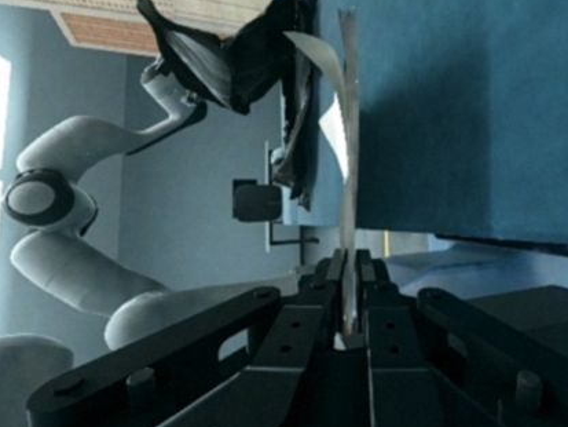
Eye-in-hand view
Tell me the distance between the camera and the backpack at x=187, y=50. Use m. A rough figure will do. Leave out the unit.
0.59
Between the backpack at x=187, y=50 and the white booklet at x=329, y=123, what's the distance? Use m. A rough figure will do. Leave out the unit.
0.40
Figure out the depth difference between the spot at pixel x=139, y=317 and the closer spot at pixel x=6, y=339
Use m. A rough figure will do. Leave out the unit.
0.35
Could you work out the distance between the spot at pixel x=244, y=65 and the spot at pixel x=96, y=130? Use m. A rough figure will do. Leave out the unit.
0.46
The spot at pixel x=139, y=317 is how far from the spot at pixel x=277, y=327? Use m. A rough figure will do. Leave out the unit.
0.73
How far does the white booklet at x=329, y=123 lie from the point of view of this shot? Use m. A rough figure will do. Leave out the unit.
0.31
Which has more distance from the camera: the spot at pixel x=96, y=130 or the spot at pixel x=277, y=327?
spot at pixel x=96, y=130
